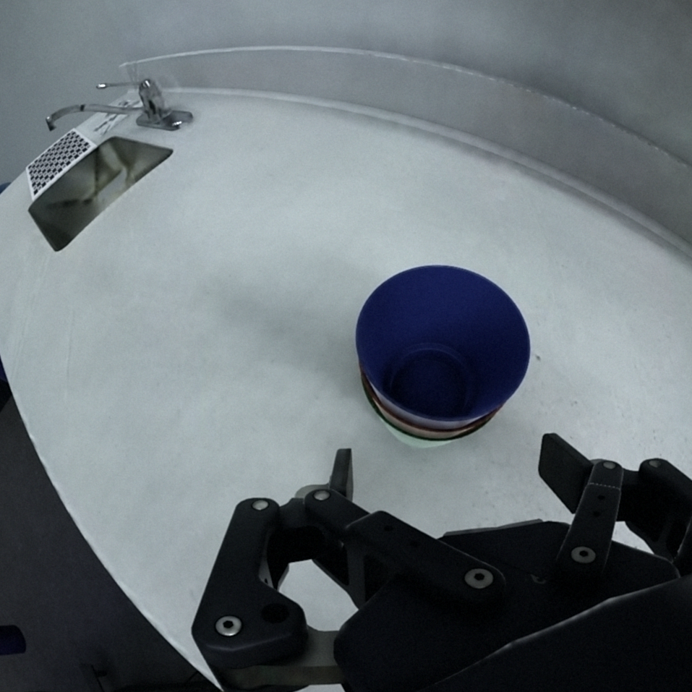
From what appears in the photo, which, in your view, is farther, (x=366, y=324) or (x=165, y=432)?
(x=165, y=432)

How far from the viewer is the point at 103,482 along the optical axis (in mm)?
240

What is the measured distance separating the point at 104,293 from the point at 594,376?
49.4cm

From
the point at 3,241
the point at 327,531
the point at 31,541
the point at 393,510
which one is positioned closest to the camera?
the point at 327,531

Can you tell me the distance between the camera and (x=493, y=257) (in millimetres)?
308

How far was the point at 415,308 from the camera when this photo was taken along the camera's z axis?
0.191 meters

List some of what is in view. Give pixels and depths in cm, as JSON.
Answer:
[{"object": "checkered board", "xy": [46, 168], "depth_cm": 59.2}, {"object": "blue cup", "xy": [424, 332], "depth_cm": 20.9}]

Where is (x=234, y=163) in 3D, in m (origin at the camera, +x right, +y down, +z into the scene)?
(-0.153, -0.247, 0.431)

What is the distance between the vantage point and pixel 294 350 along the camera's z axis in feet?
0.926

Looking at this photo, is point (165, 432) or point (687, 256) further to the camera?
point (687, 256)

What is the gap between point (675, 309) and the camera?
0.853 feet

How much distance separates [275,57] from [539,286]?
1.812 feet

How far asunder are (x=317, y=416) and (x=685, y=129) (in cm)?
48.1

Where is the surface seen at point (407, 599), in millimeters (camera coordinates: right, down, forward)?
(13, 54, 63)

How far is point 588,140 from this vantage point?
0.300 meters

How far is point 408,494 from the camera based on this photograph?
0.222 metres

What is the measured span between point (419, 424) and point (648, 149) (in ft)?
1.320

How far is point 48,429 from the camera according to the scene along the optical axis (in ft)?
0.878
